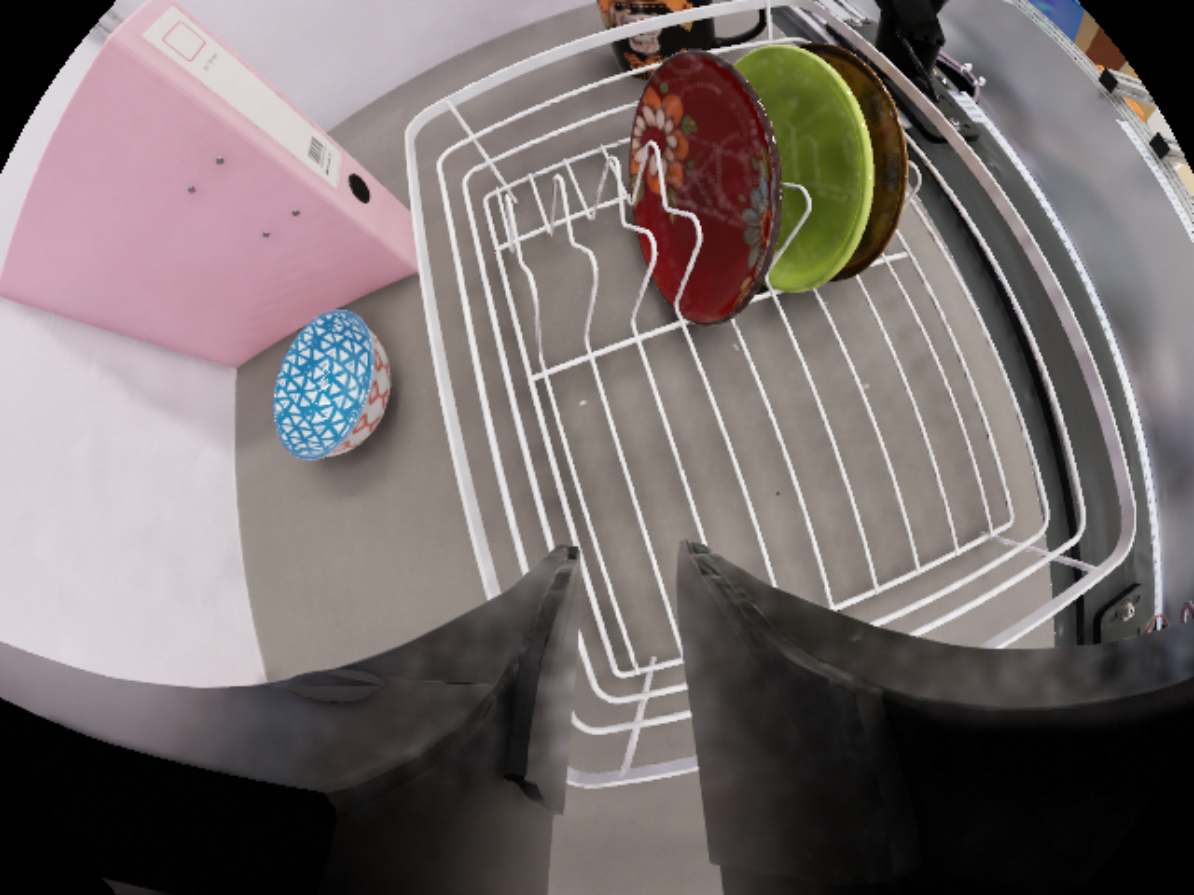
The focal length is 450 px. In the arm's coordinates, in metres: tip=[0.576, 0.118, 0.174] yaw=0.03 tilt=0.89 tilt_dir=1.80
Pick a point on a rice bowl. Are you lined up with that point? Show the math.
Rice bowl: pixel (340, 398)
Where the gripper would land if it went straight down: (678, 519)
Error right in the picture ≈ -0.272 m
Error up in the picture ≈ 0.096 m
Picture right, in the arm's axes = (cos(yaw), sin(yaw)) = (cos(0.03), sin(0.03)) = (1.000, 0.030)
Picture up, in the arm's axes = (-sin(yaw), cos(yaw)) = (-0.030, 1.000)
Move = error right × picture right + error up × picture up = -0.272 × (1.000, 0.030) + 0.096 × (-0.030, 1.000) = (-0.275, 0.088) m
New position = tip + move = (0.576, 0.118) + (-0.275, 0.088) = (0.301, 0.206) m
Distance to move = √((-0.275)² + 0.088²) = 0.289 m
Lined up (within 0.02 m)? 0.289 ≥ 0.02, so no
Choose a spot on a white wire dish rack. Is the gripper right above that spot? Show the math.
White wire dish rack: pixel (965, 150)
Where the gripper would land if it went straight down: (678, 519)
Error right in the picture ≈ 0.181 m
Error up in the picture ≈ 0.183 m
Picture right, in the arm's axes = (cos(yaw), sin(yaw)) = (cos(0.03), sin(0.03)) = (1.000, 0.030)
Picture up, in the arm's axes = (-sin(yaw), cos(yaw)) = (-0.030, 1.000)
Move = error right × picture right + error up × picture up = 0.181 × (1.000, 0.030) + 0.183 × (-0.030, 1.000) = (0.176, 0.188) m
New position = tip + move = (0.576, 0.118) + (0.176, 0.188) = (0.752, 0.306) m
Distance to move = √(0.176² + 0.188²) = 0.258 m
Lined up (within 0.02 m)? 0.258 ≥ 0.02, so no
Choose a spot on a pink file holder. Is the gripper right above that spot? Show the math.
Pink file holder: pixel (168, 170)
Where the gripper would land if it went straight down: (678, 519)
Error right in the picture ≈ -0.267 m
Error up in the picture ≈ 0.195 m
Picture right, in the arm's axes = (cos(yaw), sin(yaw)) = (cos(0.03), sin(0.03)) = (1.000, 0.030)
Picture up, in the arm's axes = (-sin(yaw), cos(yaw)) = (-0.030, 1.000)
Move = error right × picture right + error up × picture up = -0.267 × (1.000, 0.030) + 0.195 × (-0.030, 1.000) = (-0.273, 0.187) m
New position = tip + move = (0.576, 0.118) + (-0.273, 0.187) = (0.303, 0.305) m
Distance to move = √((-0.273)² + 0.187²) = 0.331 m
Lined up (within 0.02 m)? 0.331 ≥ 0.02, so no
